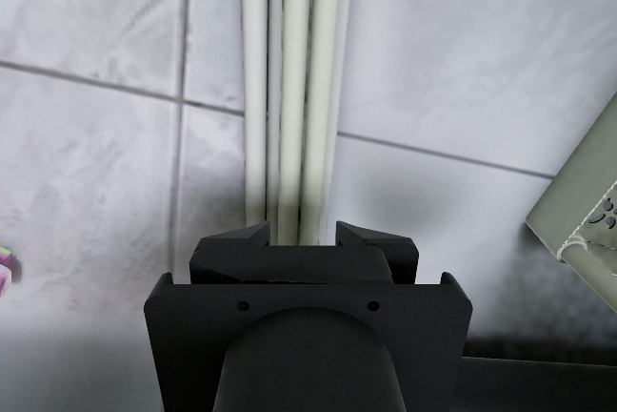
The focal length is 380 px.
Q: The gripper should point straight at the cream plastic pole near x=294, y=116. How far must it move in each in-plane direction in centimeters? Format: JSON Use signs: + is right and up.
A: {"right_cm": -0.5, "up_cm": 5.6}
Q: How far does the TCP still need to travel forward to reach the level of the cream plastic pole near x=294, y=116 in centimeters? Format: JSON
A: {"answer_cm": 5.1}
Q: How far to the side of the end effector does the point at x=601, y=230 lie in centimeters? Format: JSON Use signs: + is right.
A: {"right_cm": 25.2}
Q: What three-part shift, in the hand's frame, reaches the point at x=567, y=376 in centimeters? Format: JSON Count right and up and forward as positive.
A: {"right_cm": 22.5, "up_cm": -15.9, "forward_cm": 3.7}
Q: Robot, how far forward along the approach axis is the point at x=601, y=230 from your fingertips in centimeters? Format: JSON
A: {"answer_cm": 8.6}
